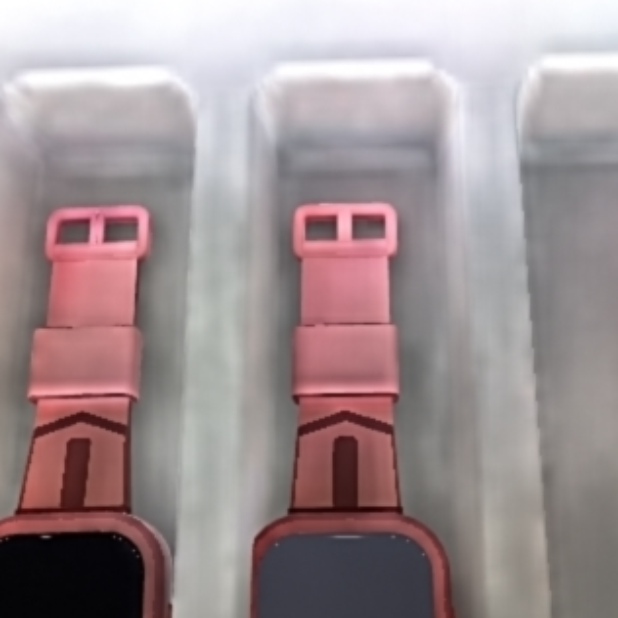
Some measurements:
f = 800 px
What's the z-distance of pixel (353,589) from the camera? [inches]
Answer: 6 inches
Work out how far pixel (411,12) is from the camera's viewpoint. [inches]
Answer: 8 inches
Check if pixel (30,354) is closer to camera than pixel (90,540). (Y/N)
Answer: N
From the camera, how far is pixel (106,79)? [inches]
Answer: 8 inches
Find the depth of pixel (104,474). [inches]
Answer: 7 inches
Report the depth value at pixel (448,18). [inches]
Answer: 8 inches
